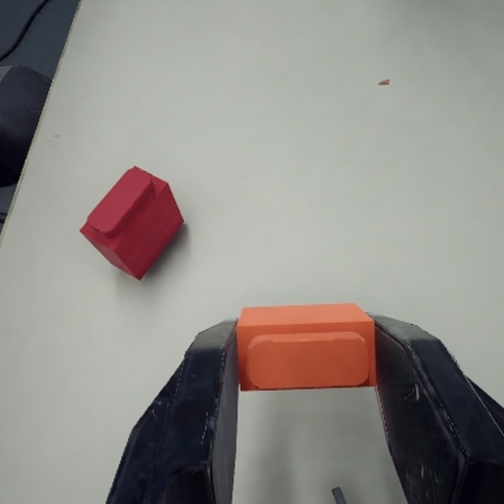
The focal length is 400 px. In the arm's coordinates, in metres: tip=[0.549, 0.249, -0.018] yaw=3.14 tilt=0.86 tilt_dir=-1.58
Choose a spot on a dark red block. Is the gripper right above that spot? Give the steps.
Dark red block: pixel (131, 213)
Where the gripper would land: (293, 352)
Error right in the image ~ -0.053 m
Error up in the image ~ 0.043 m
Image right, in the arm's axes = (cos(yaw), sin(yaw)) = (cos(3.14), sin(3.14)) = (-1.000, 0.002)
Image up, in the arm's axes = (-sin(yaw), cos(yaw)) = (-0.002, -1.000)
Move = error right * image right + error up * image up = -0.053 * (-1.000, 0.002) + 0.043 * (-0.002, -1.000) = (0.053, -0.043) m
Goal = tip + move = (0.549, 0.249) + (0.053, -0.043) = (0.602, 0.206) m
Distance to move = sqrt(0.053**2 + (-0.043)**2) = 0.068 m
Lined up (within 0.02 m)? 0.068 >= 0.02, so no
